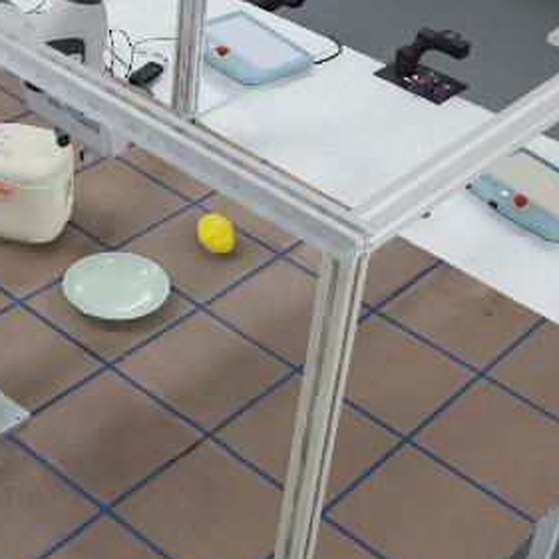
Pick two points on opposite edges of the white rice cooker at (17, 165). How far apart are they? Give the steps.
True size ≈ 22.7 cm
Opposite edges: (17, 123), (17, 240)
Apparent size = 240 − 123 = 117 px
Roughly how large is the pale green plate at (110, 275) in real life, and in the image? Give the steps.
True size ≈ 19.8 cm
Opposite edges: (63, 286), (169, 286)
Apparent size = 169 − 63 = 106 px
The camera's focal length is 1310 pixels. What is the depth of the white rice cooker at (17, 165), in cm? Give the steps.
Distance from the camera = focal length × true size / apparent size = 1310 × 22.7 / 117 = 254.2 cm
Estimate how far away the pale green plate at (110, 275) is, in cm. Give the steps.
Distance from the camera = focal length × true size / apparent size = 1310 × 19.8 / 106 = 244.7 cm
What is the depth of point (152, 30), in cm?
348.4
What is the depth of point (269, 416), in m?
2.269
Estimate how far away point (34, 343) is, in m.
2.357
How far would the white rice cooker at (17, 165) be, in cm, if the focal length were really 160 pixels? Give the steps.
Distance from the camera = focal length × true size / apparent size = 160 × 22.7 / 117 = 31.0 cm
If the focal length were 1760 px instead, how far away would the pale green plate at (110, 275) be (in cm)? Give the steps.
Distance from the camera = focal length × true size / apparent size = 1760 × 19.8 / 106 = 328.8 cm
